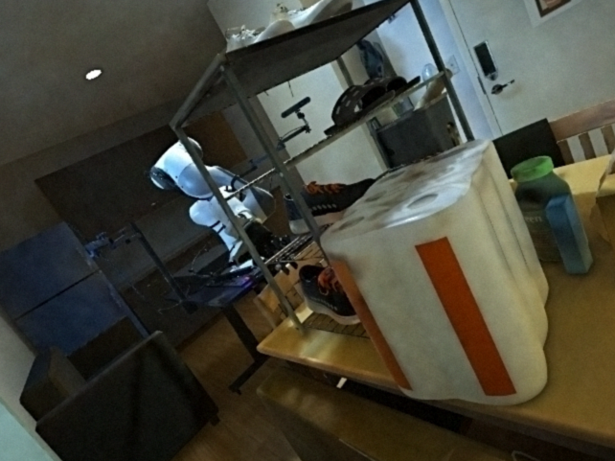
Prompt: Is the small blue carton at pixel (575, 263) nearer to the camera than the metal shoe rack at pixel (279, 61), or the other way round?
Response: The small blue carton.

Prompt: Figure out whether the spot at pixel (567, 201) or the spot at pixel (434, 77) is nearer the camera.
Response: The spot at pixel (567, 201).

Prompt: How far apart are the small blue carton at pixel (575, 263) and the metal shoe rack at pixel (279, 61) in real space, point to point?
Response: About 685mm.

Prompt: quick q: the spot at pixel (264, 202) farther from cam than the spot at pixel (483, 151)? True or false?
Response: True.

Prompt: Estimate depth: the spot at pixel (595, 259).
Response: About 660mm.

